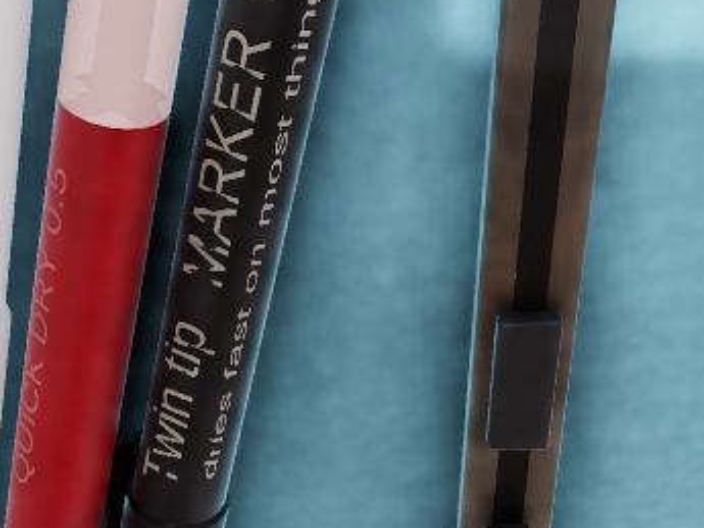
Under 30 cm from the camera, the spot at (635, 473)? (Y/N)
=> Y.
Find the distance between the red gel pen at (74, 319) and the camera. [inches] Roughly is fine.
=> 6 in.
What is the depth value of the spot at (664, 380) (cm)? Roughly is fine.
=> 17 cm.
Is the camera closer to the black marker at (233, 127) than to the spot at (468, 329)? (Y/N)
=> Y.
